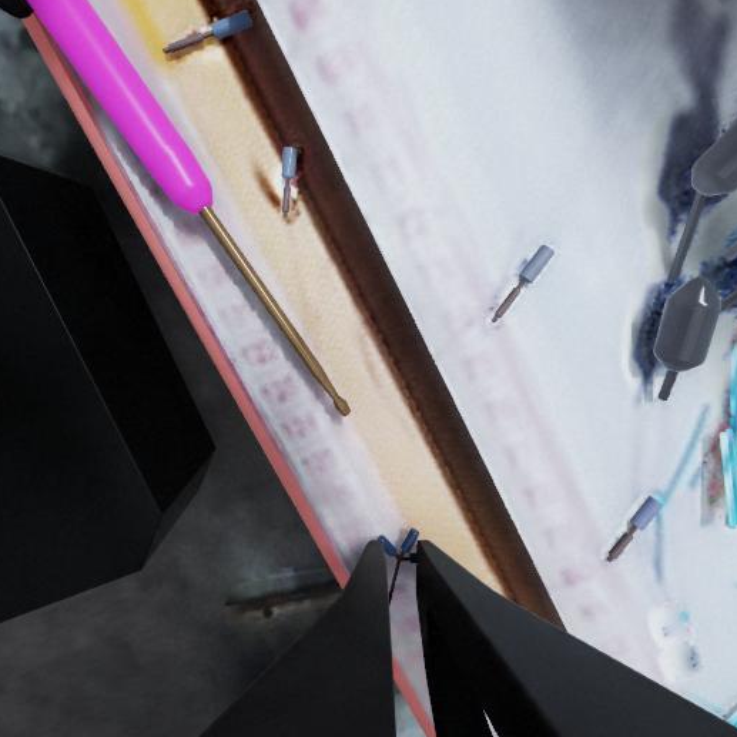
The small connector located at (642, 515) is at a depth of nine centimetres.
The point at (6, 485) has a depth from the camera of fifty-two centimetres.
Between the point at (123, 261) and the point at (583, 238), the lens is nearest to the point at (583, 238).
